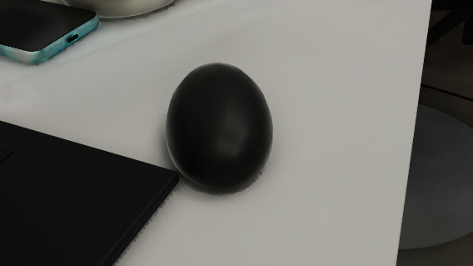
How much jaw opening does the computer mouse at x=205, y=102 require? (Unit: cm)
About 6cm
